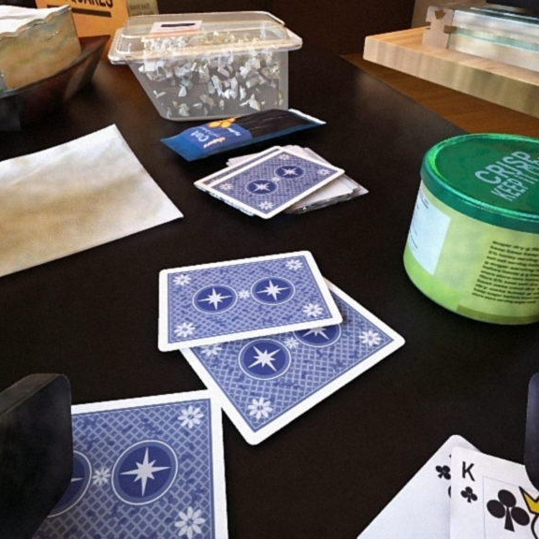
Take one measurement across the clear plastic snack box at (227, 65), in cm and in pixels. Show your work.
Real size ≈ 14.9 cm
Edges: (131, 69), (288, 63)
Size in the image = √((288 − 131)² + (69 − 63)²) = 157 px
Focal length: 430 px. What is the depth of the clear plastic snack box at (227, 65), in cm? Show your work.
Distance from the camera = focal length × real size / size in the image = 430 × 14.9 / 157 = 40.8 cm
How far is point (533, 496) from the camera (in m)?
0.146
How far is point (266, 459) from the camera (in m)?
0.160
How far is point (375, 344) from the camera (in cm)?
20.0
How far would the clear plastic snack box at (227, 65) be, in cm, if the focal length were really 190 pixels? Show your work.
Distance from the camera = focal length × real size / size in the image = 190 × 14.9 / 157 = 18.0 cm
